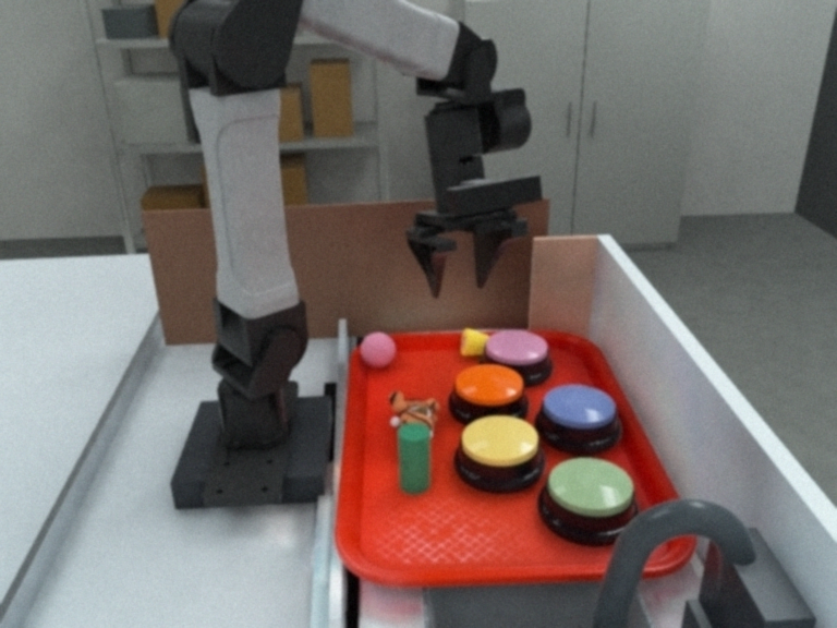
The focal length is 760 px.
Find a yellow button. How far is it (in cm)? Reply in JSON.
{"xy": [510, 469], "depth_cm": 67.8}
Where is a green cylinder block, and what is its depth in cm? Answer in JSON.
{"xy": [416, 442], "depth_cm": 66.2}
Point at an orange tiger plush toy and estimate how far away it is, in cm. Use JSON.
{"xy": [431, 406], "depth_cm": 77.6}
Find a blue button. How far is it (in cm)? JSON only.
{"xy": [568, 417], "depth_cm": 73.5}
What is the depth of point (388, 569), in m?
0.605
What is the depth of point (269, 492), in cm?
67.5
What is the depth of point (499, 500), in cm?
67.9
